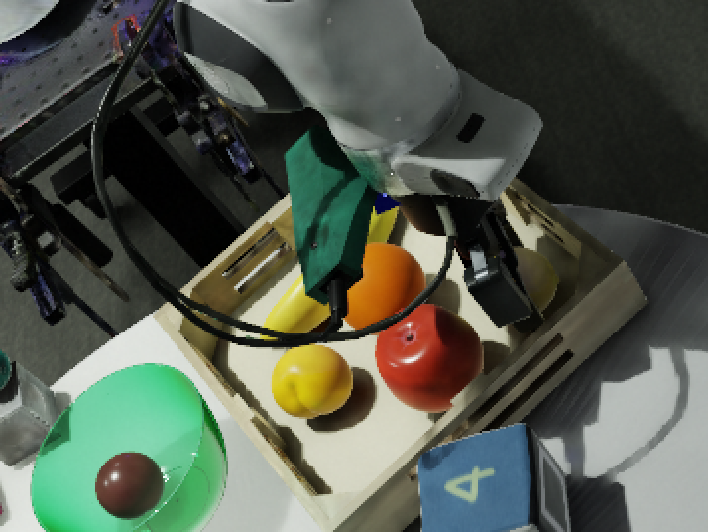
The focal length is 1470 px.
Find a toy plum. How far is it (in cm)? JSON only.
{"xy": [137, 485], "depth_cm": 112.1}
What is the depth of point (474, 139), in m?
0.903
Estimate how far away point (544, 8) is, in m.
2.467
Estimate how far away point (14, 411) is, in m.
1.215
